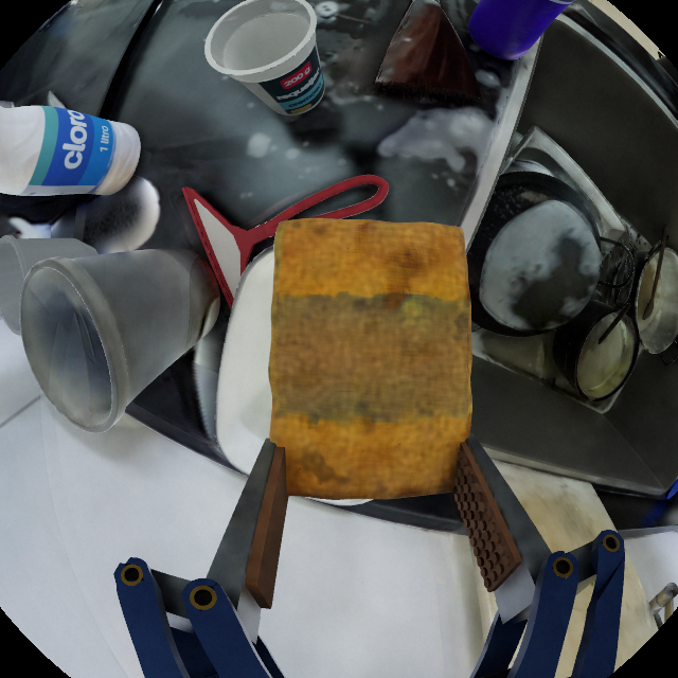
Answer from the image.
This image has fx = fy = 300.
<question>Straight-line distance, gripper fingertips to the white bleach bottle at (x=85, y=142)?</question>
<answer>308mm</answer>
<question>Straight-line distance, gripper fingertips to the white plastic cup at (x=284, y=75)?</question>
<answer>212mm</answer>
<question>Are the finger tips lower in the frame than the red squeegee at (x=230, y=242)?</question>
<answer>yes</answer>
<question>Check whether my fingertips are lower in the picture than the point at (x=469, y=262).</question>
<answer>yes</answer>
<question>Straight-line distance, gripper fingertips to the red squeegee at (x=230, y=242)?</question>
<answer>206mm</answer>
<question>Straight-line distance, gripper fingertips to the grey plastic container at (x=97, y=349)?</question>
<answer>246mm</answer>
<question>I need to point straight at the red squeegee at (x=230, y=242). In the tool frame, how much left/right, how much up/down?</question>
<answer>104mm to the left; 72mm up</answer>
